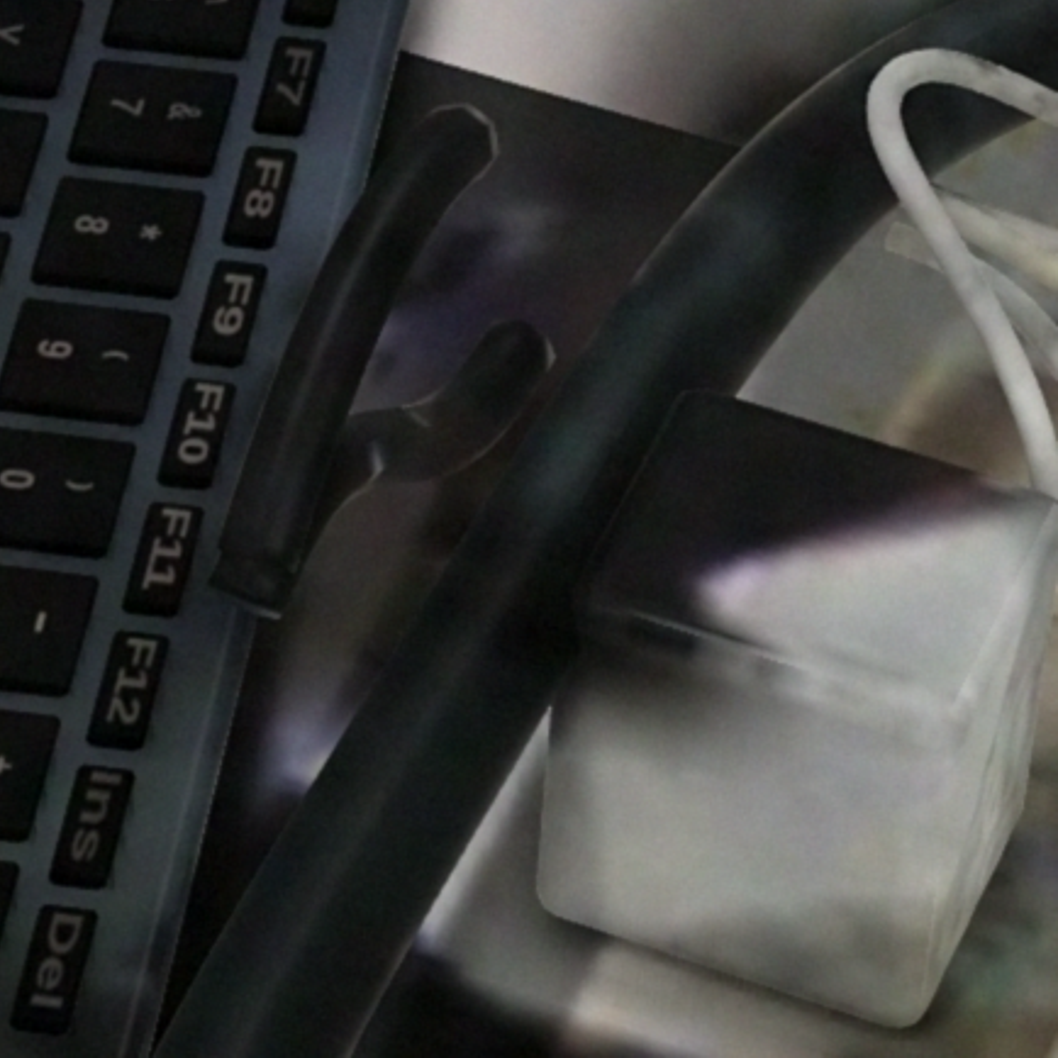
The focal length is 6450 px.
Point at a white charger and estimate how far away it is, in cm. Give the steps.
Position in the image: (749, 808)
Opposite edges: (714, 970), (877, 441)
Size in pixels = √((877 - 714)² + (970 - 441)²) = 554 px
True size ≈ 5.2 cm
Depth = focal length · true size / size in pixels = 6450 · 5.2 / 554 = 60.5 cm
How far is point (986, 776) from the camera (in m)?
0.593
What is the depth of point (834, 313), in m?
0.676
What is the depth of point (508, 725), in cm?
57.3
